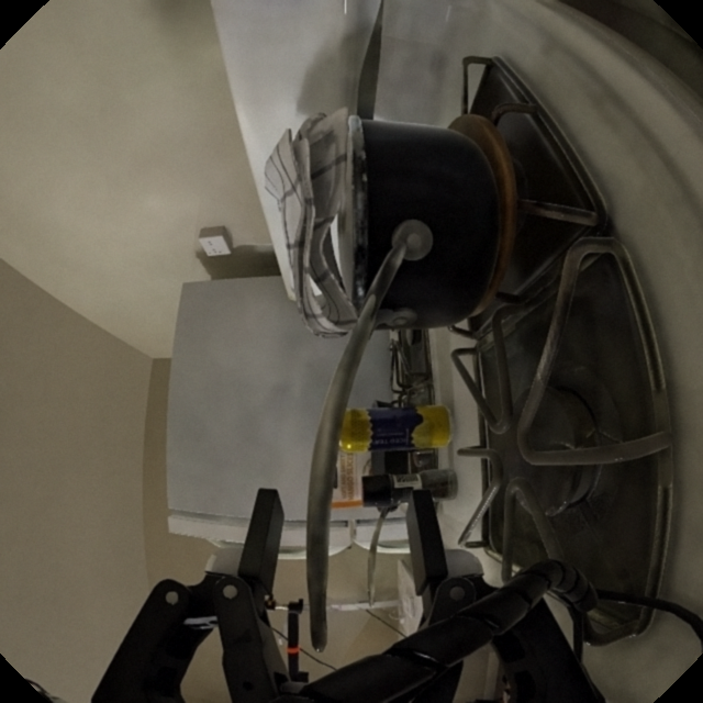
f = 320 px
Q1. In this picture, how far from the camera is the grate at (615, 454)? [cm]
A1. It's about 9.5cm away.

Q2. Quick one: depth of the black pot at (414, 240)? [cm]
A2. Roughly 15.9cm from the viewpoint.

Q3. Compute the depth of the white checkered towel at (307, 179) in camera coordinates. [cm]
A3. 14.7cm, roughly.

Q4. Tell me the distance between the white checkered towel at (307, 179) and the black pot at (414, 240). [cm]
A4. Straight line: 6.5cm.

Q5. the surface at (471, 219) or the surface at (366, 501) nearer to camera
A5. Looks like the surface at (471, 219).

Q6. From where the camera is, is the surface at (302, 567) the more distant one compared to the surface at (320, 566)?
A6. yes

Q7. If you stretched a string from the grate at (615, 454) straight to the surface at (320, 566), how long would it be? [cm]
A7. Best guess: 12.1cm.

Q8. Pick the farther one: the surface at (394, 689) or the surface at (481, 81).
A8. The more distant is the surface at (481, 81).

